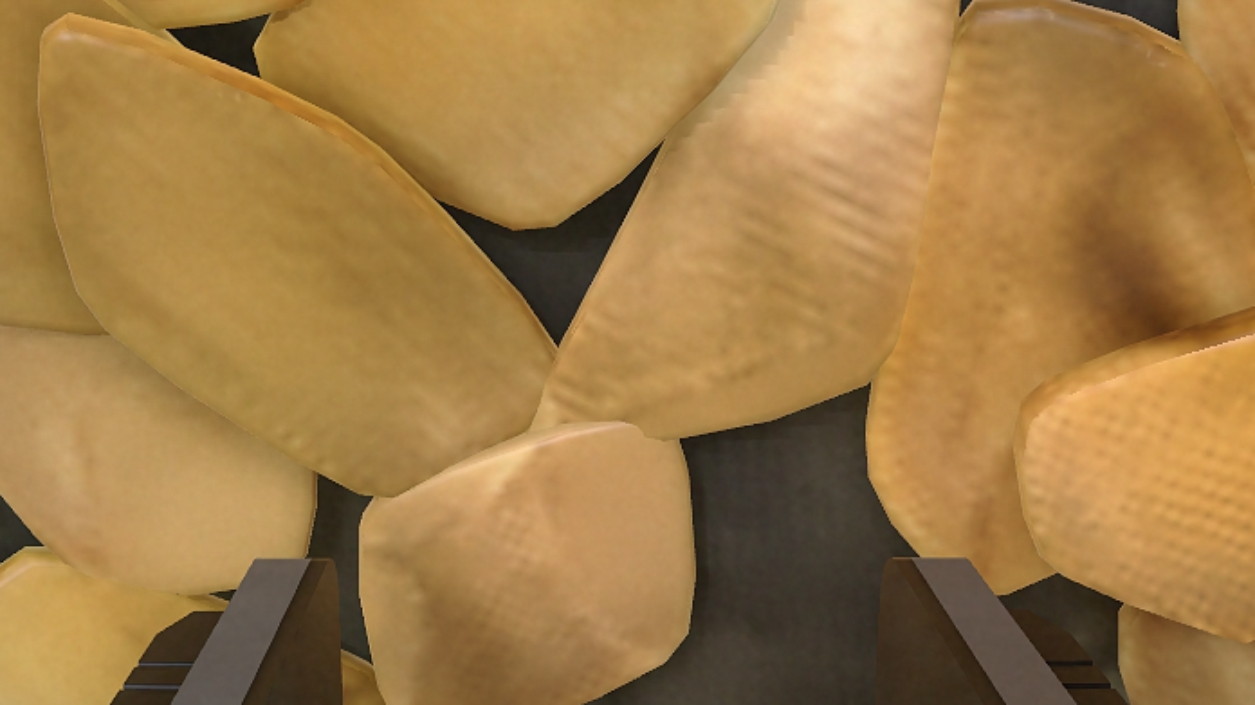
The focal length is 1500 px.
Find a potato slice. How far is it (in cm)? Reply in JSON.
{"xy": [493, 567], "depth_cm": 16.6}
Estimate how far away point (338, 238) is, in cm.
14.8
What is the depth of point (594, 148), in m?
0.145
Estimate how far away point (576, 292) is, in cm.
16.4
